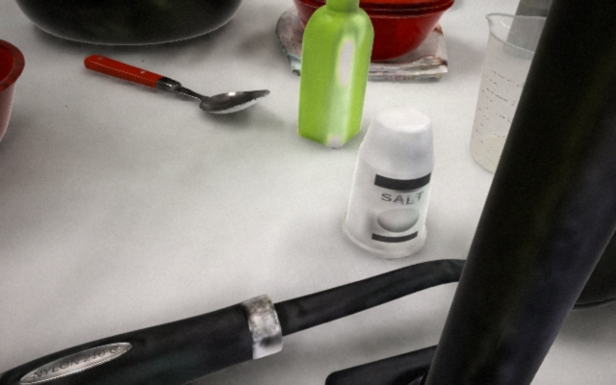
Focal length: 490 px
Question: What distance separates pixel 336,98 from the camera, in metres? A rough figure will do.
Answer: About 0.32 m

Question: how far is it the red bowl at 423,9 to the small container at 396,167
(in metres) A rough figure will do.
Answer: About 0.24 m

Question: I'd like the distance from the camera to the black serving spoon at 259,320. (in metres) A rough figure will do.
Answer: About 0.18 m

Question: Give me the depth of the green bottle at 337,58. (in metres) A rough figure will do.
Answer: About 0.31 m

